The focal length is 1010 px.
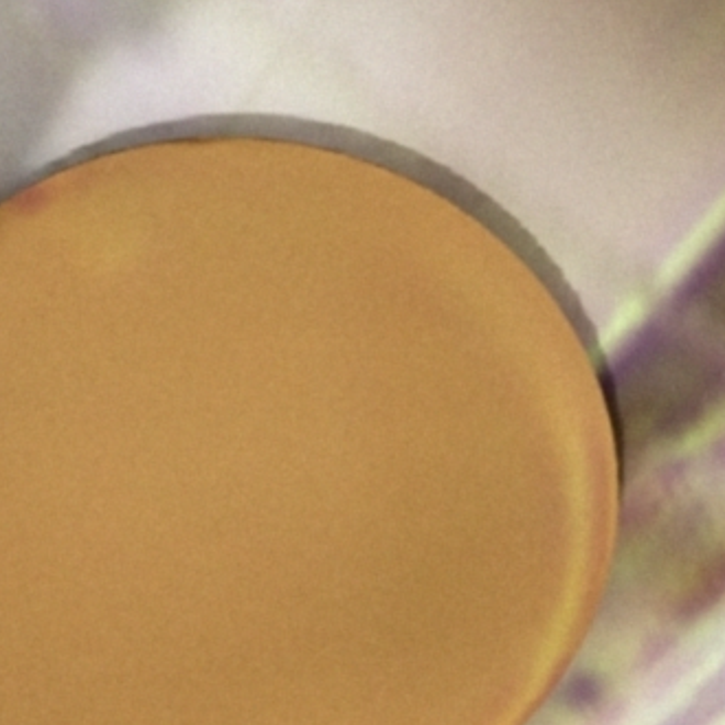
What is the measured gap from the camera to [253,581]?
0.08m

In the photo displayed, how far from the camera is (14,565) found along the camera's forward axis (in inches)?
2.91

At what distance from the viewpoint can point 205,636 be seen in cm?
7.7

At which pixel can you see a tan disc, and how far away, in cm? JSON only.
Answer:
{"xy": [277, 578], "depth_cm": 7.6}

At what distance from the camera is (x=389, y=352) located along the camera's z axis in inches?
2.81

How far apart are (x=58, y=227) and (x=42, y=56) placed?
1.1 centimetres

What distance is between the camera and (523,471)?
0.07 metres

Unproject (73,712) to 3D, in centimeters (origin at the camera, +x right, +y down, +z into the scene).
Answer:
(-2.3, 2.7, 7.8)

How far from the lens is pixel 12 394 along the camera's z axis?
0.229ft

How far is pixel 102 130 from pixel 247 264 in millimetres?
13

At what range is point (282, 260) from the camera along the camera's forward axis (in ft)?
0.23

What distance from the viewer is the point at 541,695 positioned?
0.268 feet

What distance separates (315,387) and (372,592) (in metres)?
0.02

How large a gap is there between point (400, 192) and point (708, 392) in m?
0.03

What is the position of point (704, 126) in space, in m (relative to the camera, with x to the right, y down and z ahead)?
(0.023, -0.016, 0.071)
